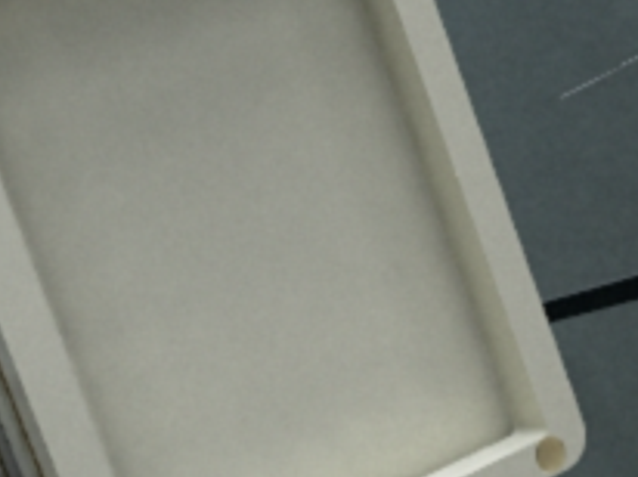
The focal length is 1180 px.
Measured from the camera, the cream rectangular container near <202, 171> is 22.8 inches away.
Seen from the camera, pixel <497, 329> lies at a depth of 24.7 inches.
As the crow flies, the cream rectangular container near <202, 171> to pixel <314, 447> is 5.8 inches.
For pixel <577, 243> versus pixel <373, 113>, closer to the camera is pixel <373, 113>.
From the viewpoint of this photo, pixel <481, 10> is 76.3 inches away.
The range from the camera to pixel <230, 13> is 23.5 inches.
